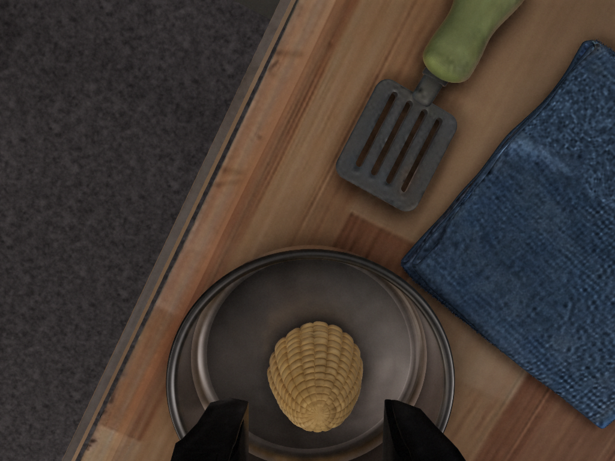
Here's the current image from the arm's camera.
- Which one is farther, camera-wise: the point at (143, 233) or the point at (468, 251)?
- The point at (143, 233).
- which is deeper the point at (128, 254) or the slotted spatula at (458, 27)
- The point at (128, 254).
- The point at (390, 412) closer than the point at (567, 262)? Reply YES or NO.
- YES.
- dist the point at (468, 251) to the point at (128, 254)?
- 0.686 metres.
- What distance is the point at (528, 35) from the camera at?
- 0.231 metres.
